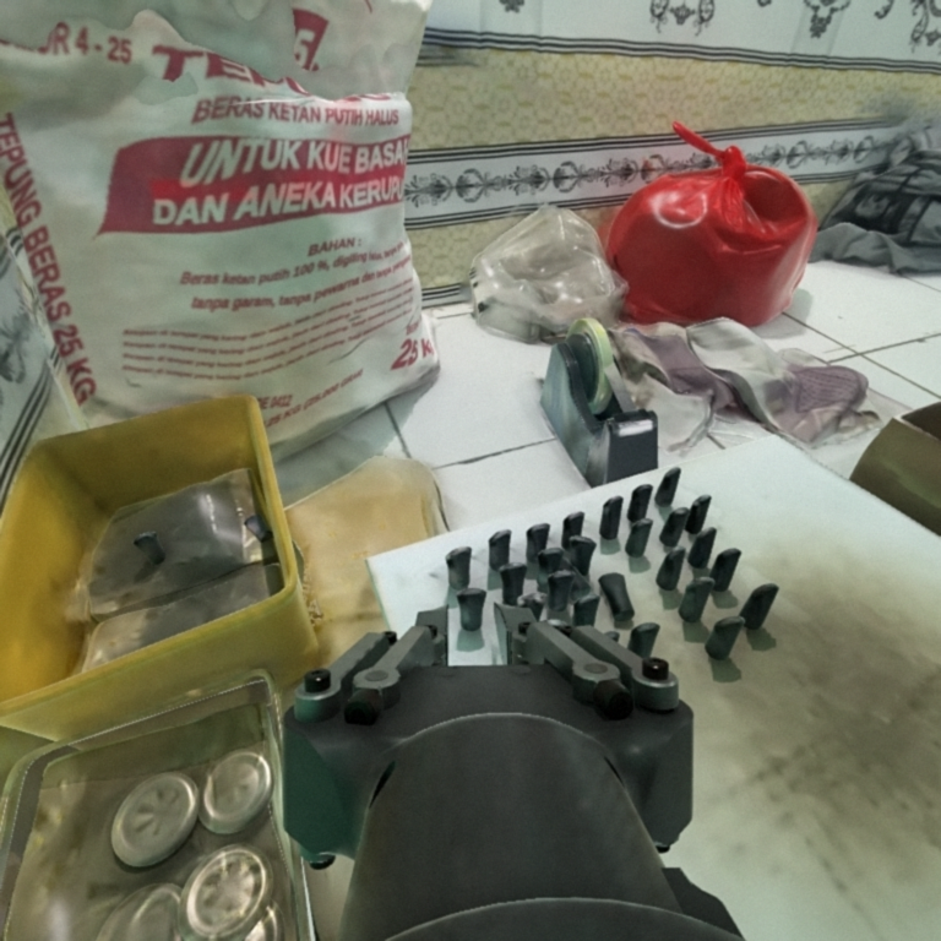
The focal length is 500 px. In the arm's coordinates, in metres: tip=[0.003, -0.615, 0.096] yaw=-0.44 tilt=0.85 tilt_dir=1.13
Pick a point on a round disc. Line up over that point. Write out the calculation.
Round disc: pixel (147, 825)
Where the gripper would land: (470, 626)
Error right in the picture ≈ -0.156 m
Error up in the picture ≈ -0.059 m
Picture right, in the arm's axes = (cos(yaw), sin(yaw)) = (cos(-0.44), sin(-0.44)) = (0.905, -0.426)
Picture up, in the arm's axes = (-sin(yaw), cos(yaw)) = (0.426, 0.905)
Move = error right · picture right + error up · picture up = -0.156 · (0.905, -0.426) + (-0.059) · (0.426, 0.905) = (-0.166, 0.013) m
Goal = tip + move = (0.003, -0.615) + (-0.166, 0.013) = (-0.163, -0.602) m
Distance to move = √((-0.166)² + 0.013²) = 0.167 m
Lined up before the move (within 0.02 m)? 0.167 ≥ 0.02, so no
